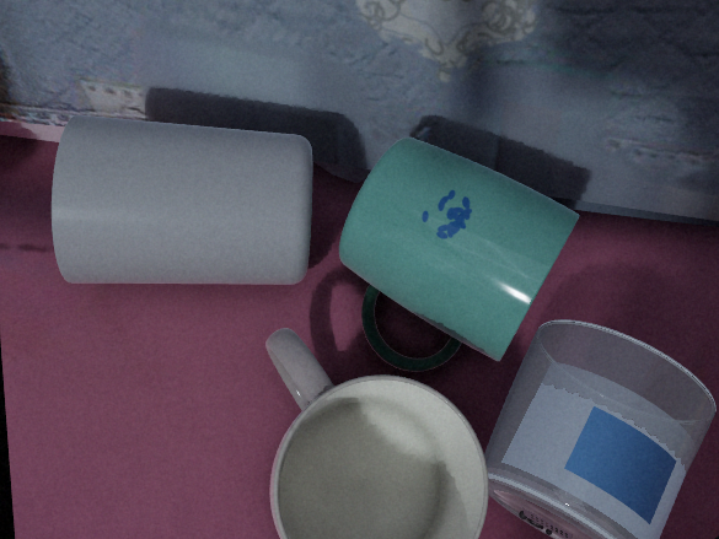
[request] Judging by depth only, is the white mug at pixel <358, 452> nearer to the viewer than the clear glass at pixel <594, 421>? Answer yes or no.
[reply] No.
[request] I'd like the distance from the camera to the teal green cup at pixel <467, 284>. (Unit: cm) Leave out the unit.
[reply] 33.9
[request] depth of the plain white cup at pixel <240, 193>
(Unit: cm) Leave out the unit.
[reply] 34.9
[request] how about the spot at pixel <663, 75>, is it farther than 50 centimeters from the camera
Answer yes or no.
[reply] No.
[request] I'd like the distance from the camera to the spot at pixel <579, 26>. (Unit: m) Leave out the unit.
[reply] 0.379
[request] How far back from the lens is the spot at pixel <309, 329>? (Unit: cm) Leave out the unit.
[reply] 40.9
